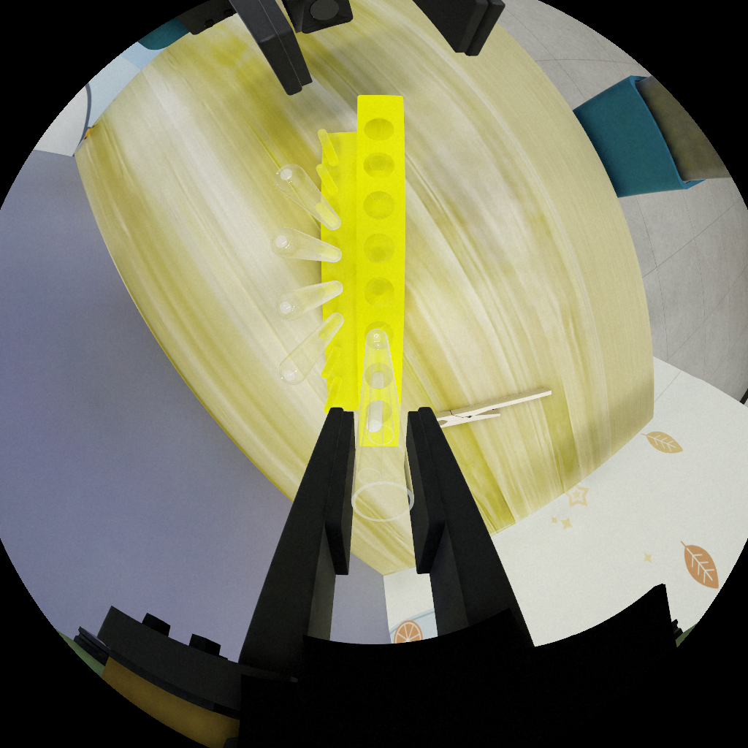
Question: Tell me the along-axis distance from the gripper's tips to the wooden test tube holder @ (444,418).
[1] 100mm
[2] 200mm
Answer: 2

Question: how far is the wooden test tube holder off the gripper centerline, left or right?
[1] left by 80mm
[2] right by 80mm
Answer: 2

